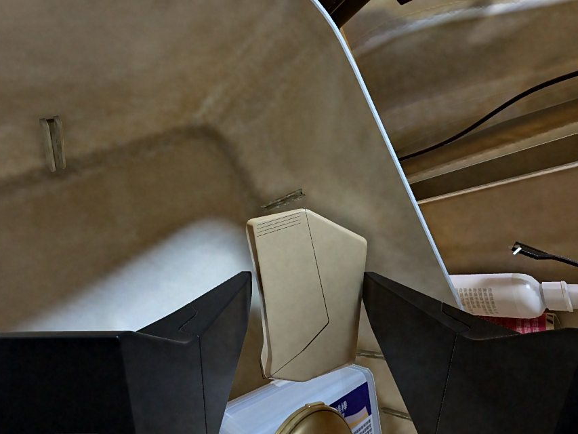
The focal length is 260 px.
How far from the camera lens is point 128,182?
0.123 meters

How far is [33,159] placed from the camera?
0.093 meters

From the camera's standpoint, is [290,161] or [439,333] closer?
[439,333]

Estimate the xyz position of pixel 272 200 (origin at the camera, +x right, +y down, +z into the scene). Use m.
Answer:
(-0.010, -0.010, 0.160)

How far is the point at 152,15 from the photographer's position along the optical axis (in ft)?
0.218

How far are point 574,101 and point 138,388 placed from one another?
551 mm

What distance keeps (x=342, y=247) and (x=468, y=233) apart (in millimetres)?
262

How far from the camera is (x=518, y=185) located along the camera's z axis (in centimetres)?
24.4

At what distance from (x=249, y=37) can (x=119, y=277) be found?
0.366 feet

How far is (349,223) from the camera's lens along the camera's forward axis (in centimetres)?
13.5

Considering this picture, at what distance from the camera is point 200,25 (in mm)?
79

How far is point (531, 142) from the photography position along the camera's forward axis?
25.2cm

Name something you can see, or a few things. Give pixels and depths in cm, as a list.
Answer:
- beige block [301, 266]: 9.9 cm

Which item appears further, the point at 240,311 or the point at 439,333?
the point at 240,311

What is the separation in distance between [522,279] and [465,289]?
0.158ft

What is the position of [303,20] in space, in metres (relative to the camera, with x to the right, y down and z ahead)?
(0.006, -0.074, 0.097)

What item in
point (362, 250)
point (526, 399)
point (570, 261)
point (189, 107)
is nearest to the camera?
point (526, 399)

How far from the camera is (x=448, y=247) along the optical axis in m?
0.311
